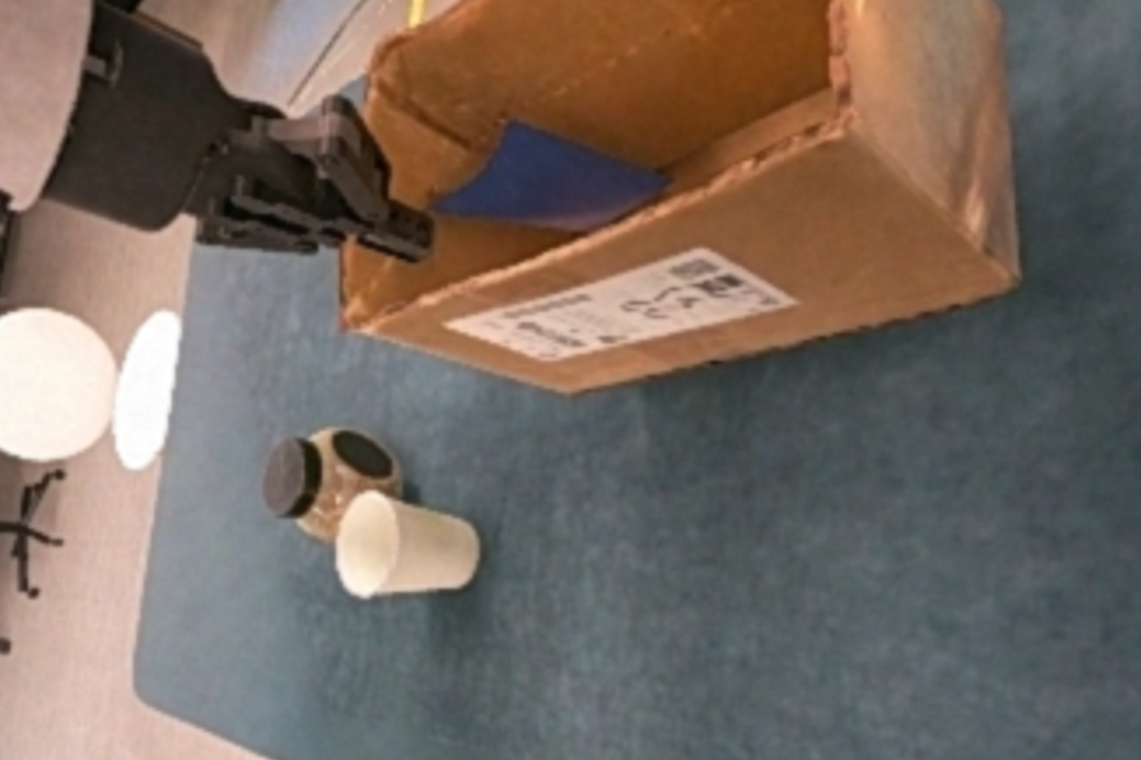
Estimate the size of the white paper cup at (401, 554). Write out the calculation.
Real span: about 10.0 cm
Edge pixels: (340, 534), (468, 577)
Span in the image = sqrt((468 - 340)^2 + (577 - 534)^2) = 135 px
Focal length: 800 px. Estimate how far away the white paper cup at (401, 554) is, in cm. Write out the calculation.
Distance = focal length * real span / span in the image = 800 * 10.0 / 135 = 59.3 cm
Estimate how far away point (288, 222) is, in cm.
36.2
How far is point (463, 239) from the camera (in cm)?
42.6
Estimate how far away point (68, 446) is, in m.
2.095
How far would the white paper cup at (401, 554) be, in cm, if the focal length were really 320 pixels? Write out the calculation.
Distance = focal length * real span / span in the image = 320 * 10.0 / 135 = 23.7 cm
